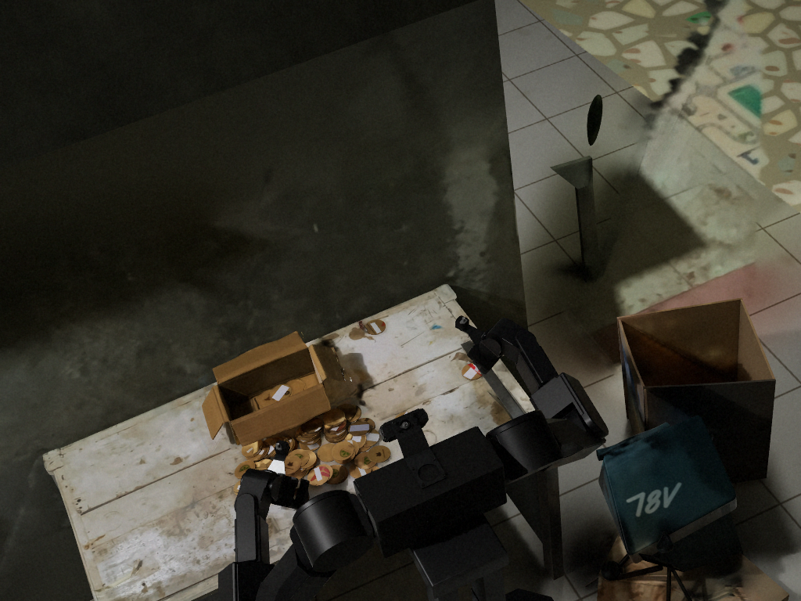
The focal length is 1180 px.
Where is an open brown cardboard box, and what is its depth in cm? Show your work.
Position in the image: (271, 358)
Endpoints: (204, 416), (339, 361)
Size in pixels = √((339 - 204)² + (416 - 361)²) = 146 px
Actual size ≈ 35.7 cm
Distance from the camera = focal length × actual size / size in pixels = 1180 × 35.7 / 146 = 288.5 cm
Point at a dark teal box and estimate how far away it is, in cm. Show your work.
Position in the image: (644, 495)
Endpoints: (609, 510), (723, 464)
Size in pixels = √((723 - 609)² + (510 - 464)²) = 123 px
Actual size ≈ 30.9 cm
Distance from the camera = focal length × actual size / size in pixels = 1180 × 30.9 / 123 = 296.4 cm
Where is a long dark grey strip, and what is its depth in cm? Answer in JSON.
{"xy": [497, 390], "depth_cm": 290.9}
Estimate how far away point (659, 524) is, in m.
2.919
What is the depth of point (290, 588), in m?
2.219
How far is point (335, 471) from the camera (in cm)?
279.4
